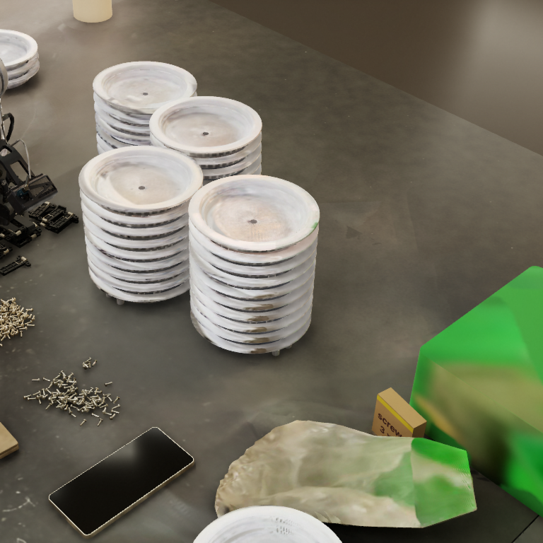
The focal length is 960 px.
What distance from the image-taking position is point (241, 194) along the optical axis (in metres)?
1.35

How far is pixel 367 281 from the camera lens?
4.979ft

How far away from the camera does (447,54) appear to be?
2.18 metres

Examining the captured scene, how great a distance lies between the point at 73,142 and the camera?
1.80 meters

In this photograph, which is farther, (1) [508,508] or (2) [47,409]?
(2) [47,409]

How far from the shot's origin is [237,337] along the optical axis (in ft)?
4.34

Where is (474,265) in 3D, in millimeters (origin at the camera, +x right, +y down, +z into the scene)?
(330, -10, 1564)

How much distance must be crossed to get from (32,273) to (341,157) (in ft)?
2.08

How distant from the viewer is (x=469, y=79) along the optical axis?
2.09 meters

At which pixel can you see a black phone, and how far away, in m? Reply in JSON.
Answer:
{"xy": [130, 486], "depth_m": 1.168}

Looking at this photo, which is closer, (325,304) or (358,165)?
(325,304)

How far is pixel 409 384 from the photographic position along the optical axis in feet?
4.40

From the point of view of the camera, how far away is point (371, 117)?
1.93 m

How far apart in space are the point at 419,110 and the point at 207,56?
490 mm

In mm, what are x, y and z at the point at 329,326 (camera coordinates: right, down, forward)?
(86, 82, 1430)

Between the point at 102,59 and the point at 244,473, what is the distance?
3.924 feet

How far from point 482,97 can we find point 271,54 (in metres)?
0.47

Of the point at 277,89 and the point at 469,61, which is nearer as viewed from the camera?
the point at 277,89
